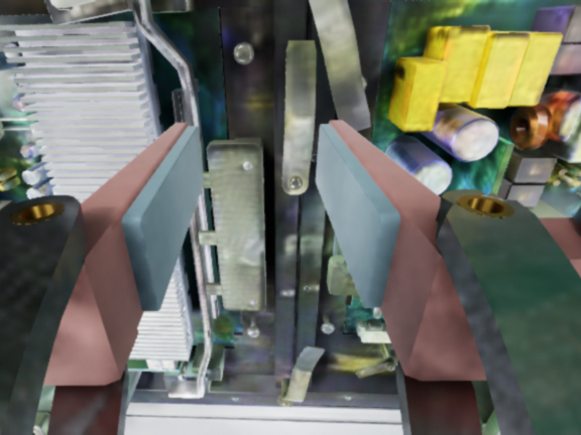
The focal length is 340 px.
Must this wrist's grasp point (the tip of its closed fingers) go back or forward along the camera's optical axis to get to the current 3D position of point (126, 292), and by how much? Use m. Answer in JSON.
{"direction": "back", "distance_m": 0.056}

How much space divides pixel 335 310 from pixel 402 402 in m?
0.189

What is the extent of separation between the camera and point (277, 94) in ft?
0.499

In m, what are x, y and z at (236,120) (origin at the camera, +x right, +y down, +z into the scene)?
(-0.028, -0.049, 0.168)

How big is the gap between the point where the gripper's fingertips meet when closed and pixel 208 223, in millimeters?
80

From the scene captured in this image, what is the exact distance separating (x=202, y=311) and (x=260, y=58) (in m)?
0.147

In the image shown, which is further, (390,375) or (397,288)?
(390,375)

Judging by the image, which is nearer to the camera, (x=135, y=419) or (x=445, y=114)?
(x=445, y=114)

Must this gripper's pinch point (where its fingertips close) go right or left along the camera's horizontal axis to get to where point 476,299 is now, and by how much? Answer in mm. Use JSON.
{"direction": "right", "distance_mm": 26}

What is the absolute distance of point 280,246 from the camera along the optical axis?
0.632 feet

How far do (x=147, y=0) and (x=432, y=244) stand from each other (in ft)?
0.424

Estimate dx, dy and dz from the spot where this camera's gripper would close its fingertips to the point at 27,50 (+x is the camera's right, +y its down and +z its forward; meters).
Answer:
(-0.084, -0.040, 0.005)

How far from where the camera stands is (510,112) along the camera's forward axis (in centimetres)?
17.6

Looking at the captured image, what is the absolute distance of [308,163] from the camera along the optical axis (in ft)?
0.480

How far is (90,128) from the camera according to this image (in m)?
0.127

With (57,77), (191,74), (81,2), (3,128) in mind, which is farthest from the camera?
(3,128)

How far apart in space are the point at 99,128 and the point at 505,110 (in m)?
0.185

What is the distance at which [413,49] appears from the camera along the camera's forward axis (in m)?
0.160

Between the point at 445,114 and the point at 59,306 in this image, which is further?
the point at 445,114

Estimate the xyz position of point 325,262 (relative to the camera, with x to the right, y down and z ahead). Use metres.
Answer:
(0.021, 0.028, 0.217)

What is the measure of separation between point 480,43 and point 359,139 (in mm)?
92

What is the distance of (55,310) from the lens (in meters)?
0.029

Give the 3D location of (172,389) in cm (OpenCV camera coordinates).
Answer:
(-8.0, 11.6, 22.2)

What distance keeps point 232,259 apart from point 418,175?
3.92 inches

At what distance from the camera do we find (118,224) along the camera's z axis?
0.160 ft

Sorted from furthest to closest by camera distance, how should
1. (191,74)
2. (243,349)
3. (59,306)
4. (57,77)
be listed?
(243,349), (191,74), (57,77), (59,306)

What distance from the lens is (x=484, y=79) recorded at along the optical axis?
0.145 m
